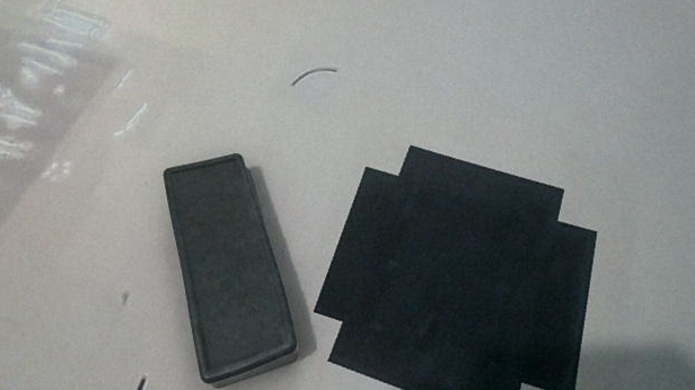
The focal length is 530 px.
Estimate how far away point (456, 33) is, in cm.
40.3
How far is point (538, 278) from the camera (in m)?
0.31
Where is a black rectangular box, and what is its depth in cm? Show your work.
Position in the image: (242, 301)
Edge pixels: (205, 160), (252, 377)
Span in the image = √((252 − 205)² + (377 − 160)²) = 222 px
Real span ≈ 12.9 cm
Distance from the camera = focal length × real span / span in the image = 530 × 12.9 / 222 = 30.8 cm
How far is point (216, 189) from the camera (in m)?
0.31
